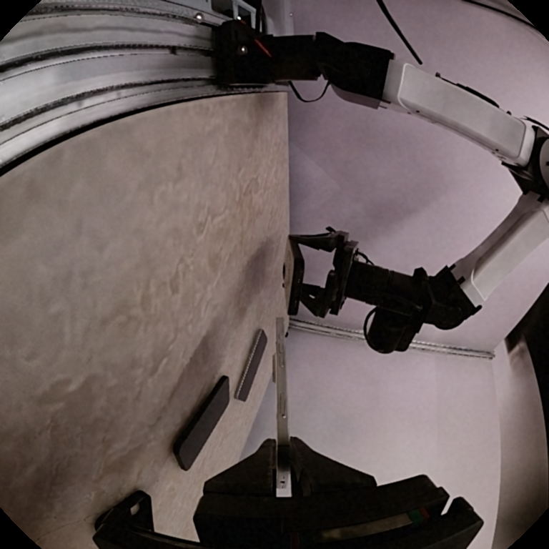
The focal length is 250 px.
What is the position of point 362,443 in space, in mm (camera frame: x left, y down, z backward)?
(-250, 484, -564)

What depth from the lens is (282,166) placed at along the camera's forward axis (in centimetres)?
44.6

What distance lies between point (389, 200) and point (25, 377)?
2.069 feet

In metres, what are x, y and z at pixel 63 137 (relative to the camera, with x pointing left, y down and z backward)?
(0.119, -0.077, -0.088)

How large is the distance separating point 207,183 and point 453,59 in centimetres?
51.9

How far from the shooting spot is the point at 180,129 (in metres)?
0.165

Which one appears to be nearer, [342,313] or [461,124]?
[461,124]

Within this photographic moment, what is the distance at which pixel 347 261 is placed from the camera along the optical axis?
0.317 meters

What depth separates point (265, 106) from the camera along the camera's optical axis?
307 millimetres

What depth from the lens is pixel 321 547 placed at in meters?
0.032

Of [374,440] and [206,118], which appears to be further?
[374,440]

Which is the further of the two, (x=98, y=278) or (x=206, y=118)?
(x=206, y=118)

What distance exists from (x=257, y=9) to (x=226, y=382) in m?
0.463

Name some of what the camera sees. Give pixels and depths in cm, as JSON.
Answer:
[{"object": "black phone", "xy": [215, 407], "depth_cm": 30.7}]

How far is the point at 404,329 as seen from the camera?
32.9 cm

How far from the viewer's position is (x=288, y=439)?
0.410 feet

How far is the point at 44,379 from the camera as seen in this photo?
8.7 cm

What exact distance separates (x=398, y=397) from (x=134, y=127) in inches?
34.34
